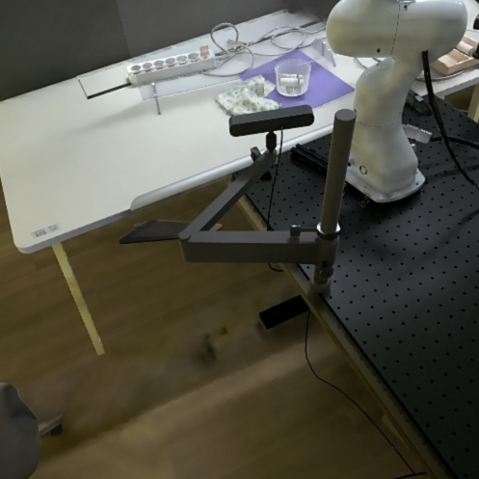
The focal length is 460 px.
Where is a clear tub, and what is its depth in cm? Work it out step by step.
Location: (283, 83)
Edge pixels: (276, 77), (309, 77)
Size in the image = 309 - 276 = 33 px
Physical size ≈ 10.2 cm
Distance from the camera = focal length · physical size / size in the image = 460 · 10.2 / 33 = 142.2 cm
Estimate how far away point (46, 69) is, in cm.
165.6
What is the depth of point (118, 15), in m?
1.618
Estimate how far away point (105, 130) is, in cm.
149.1
